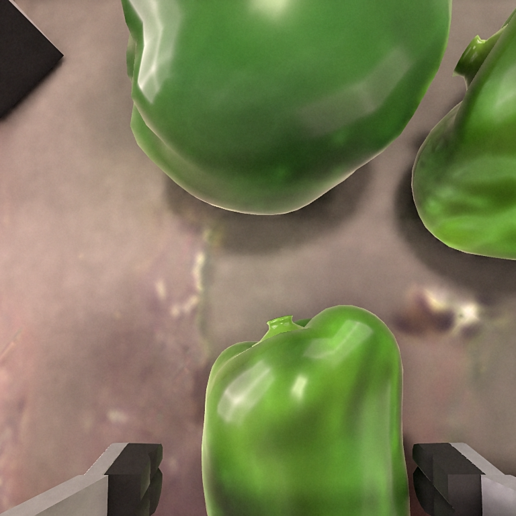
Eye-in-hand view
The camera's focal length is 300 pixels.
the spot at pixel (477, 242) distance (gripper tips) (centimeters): 10
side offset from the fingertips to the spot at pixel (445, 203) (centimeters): 6 right
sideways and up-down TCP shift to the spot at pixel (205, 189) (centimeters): 3 left and 9 up
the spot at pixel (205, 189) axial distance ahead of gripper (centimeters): 1
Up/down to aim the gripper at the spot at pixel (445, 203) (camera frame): up
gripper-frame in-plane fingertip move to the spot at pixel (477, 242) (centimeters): 7 right and 7 up
